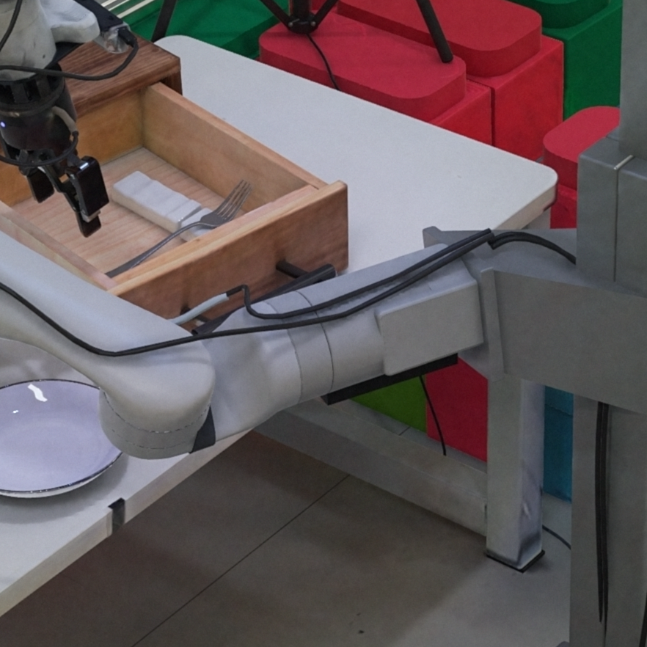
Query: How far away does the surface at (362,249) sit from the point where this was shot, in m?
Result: 2.78 meters
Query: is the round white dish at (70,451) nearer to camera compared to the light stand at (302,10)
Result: yes
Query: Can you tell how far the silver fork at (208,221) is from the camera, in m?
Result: 2.74 meters
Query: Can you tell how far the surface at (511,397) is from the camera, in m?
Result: 3.03 meters
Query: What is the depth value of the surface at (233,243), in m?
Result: 2.60 meters
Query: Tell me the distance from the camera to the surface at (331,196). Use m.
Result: 2.67 meters
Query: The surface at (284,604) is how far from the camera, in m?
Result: 3.13 meters
